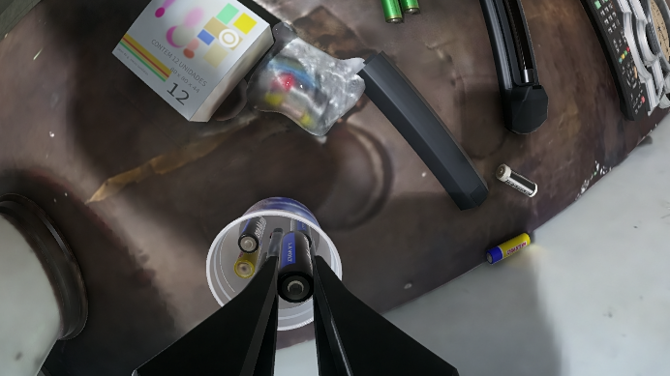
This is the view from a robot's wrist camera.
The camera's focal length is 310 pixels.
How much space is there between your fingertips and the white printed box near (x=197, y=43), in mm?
Approximately 152 millimeters
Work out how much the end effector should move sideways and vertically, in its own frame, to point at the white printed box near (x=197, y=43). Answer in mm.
Left by 63 millimeters, then up by 83 millimeters
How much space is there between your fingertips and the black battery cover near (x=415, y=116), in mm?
Approximately 158 millimeters
